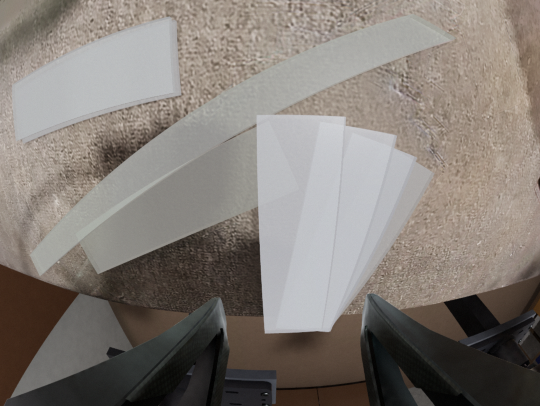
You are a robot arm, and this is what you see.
Seen from the camera, the long translucent strip at [236, 113] lies at a depth of 12 cm.
Between the surface at [272, 34] and the surface at [158, 280], the nearer to the camera turns out to be the surface at [272, 34].
Straight-line distance, the long translucent strip at [236, 113] to the surface at [158, 280]: 13 cm.
Between the surface at [402, 297] and the surface at [449, 127], the object deeper in the scene is the surface at [402, 297].
Relative to the camera, the surface at [257, 396] sits at a depth of 22 cm.
Relative to the camera, the surface at [107, 125] sits at a depth of 13 cm.
